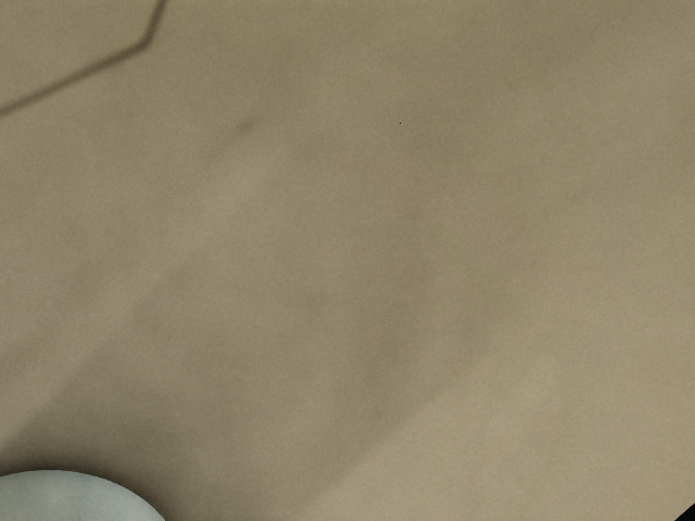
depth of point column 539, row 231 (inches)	12
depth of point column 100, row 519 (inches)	11
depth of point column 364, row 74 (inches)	11
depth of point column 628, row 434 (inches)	13
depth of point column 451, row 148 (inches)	11
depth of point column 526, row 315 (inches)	12
